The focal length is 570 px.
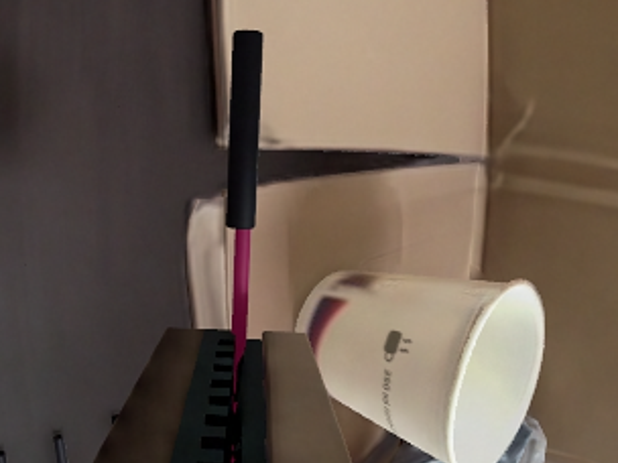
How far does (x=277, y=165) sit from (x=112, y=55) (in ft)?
0.26

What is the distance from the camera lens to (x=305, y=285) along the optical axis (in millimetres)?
235

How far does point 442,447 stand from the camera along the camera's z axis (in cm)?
17.9

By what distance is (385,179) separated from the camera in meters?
0.26

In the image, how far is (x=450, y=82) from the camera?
28.5 cm

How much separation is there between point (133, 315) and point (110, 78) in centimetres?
7.7

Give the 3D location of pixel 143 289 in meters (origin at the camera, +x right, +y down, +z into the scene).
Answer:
(-0.054, 0.018, 0.180)

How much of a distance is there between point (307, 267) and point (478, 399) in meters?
0.09

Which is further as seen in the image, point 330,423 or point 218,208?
point 218,208

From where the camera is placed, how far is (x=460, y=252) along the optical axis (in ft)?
1.08

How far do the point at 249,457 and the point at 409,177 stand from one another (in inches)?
9.69

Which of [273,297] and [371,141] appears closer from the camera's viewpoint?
[273,297]

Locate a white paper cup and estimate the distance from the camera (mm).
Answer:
(429, 350), 182 mm

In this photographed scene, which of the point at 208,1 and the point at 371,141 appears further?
the point at 371,141

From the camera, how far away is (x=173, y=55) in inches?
6.95

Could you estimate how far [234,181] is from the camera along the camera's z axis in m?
0.07

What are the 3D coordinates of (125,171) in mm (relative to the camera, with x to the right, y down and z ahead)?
(-56, -20, 169)

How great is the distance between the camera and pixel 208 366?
5.8 centimetres
